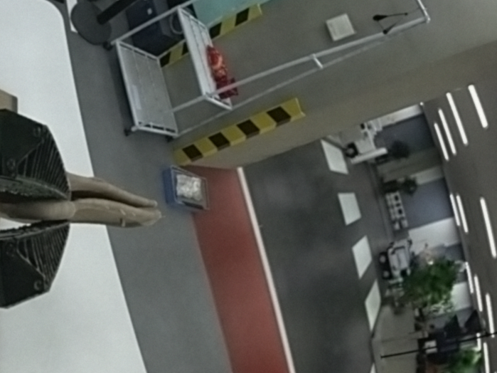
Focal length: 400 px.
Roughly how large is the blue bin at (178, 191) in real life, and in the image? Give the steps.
Real size ≈ 22.8 cm
Edge pixels: (183, 170), (187, 209)
Size in pixels = √((187 − 183)² + (209 − 170)²) = 39 px
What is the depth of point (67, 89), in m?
0.588
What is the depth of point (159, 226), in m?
2.030
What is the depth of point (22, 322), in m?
0.424
